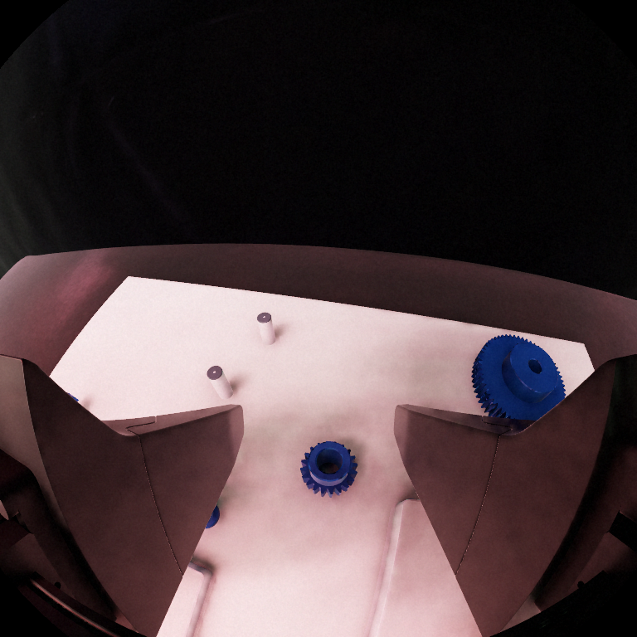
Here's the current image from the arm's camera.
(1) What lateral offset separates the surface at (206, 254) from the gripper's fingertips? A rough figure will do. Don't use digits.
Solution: Ten centimetres left
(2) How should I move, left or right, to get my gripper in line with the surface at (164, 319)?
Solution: Left
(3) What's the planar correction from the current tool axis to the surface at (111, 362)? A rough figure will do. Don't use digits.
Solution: Thirteen centimetres left, then one centimetre up
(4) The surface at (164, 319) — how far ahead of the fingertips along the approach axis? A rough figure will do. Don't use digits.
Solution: Eight centimetres
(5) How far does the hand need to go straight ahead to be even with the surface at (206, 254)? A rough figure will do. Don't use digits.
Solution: Fifteen centimetres
